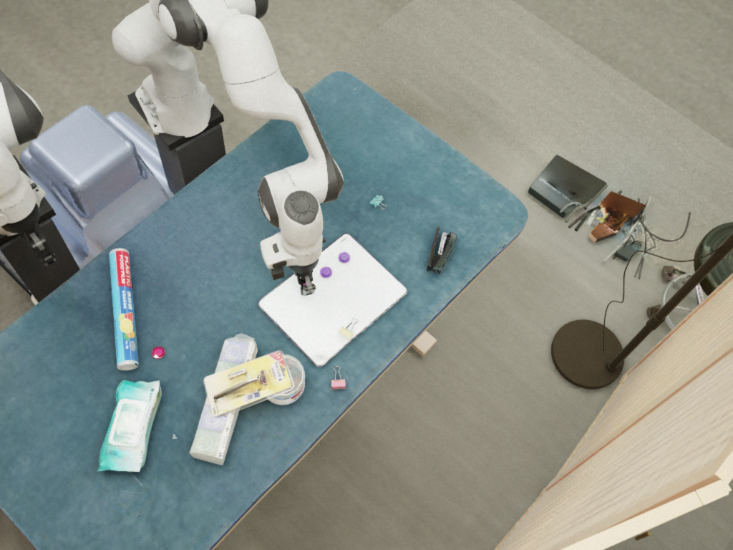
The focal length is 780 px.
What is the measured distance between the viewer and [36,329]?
1.816 m

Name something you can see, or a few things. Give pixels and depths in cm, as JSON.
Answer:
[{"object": "copper-brown block", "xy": [618, 210], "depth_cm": 293.9}, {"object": "green wet wipes pack", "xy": [126, 455], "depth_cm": 165.6}, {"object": "whiteboard", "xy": [329, 311], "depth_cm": 187.9}, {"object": "yellow razor package", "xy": [253, 379], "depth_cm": 170.2}, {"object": "dark stand", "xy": [590, 369], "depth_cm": 265.2}, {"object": "dark grey case", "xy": [572, 179], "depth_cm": 298.0}]

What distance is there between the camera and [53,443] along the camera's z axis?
5.579ft

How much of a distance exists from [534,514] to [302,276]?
974 mm

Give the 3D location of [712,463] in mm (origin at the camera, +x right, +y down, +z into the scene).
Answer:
(358, 195, 812)

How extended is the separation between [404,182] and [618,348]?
1.105 meters

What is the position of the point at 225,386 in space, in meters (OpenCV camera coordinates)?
(-0.310, 0.245, 1.726)

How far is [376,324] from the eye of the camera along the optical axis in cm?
187.9

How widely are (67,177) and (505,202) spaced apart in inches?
44.27

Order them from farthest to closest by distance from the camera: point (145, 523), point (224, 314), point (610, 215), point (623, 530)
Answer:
point (610, 215) > point (224, 314) > point (145, 523) > point (623, 530)

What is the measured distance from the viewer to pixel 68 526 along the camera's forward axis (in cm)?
162.5

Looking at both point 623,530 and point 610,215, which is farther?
point 610,215

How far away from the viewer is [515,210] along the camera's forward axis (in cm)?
205.3

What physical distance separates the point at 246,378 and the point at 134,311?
341 mm

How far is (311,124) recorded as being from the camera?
62.63 inches

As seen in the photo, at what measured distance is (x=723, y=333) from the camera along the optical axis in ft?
5.069

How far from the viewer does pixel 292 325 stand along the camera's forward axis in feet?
6.092

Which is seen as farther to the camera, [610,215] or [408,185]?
[610,215]
